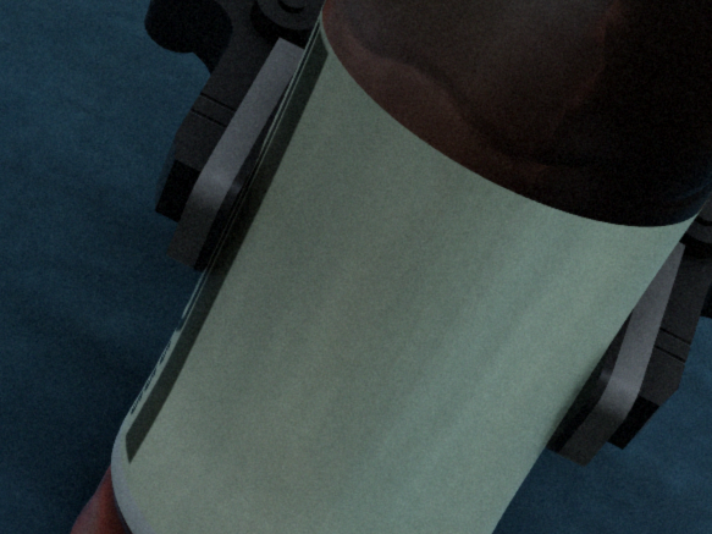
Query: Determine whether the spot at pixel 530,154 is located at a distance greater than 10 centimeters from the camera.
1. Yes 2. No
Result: 1.
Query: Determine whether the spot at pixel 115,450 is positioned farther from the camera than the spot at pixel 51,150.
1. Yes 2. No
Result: 2.
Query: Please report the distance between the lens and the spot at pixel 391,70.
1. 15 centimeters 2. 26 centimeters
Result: 2.
